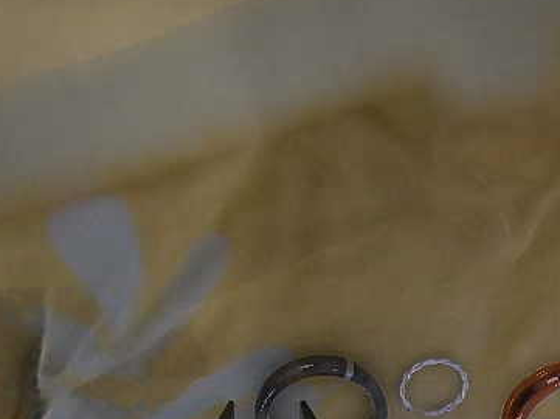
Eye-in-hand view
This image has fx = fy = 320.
Estimate how far from the lens point [404, 393] is. [centimetres] 18.6 centimeters
Estimate how far from the lens the dark brown bangle near [349, 371] is. [centimetres] 17.0 centimeters
Estimate how far from the lens point [281, 385] is. [centimetres] 16.9 centimeters
Estimate how far from the lens point [303, 376] is. [centimetres] 16.8 centimeters
Estimate how far from the lens point [315, 370] is. [centimetres] 16.8 centimeters
